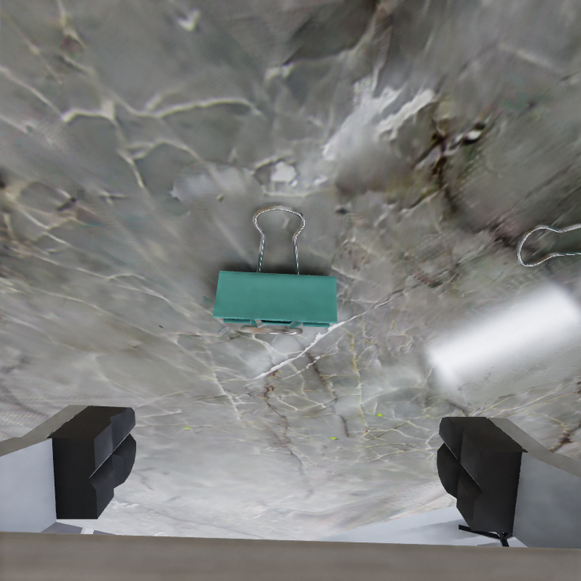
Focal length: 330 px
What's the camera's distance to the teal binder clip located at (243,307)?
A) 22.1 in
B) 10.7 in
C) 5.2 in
C
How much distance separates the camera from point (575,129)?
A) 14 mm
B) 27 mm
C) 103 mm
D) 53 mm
C
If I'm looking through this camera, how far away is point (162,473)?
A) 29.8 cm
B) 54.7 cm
A
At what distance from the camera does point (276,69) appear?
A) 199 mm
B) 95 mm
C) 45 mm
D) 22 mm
B
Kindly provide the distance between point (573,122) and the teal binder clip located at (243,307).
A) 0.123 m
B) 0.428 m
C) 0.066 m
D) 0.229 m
A
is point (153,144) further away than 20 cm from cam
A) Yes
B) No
B
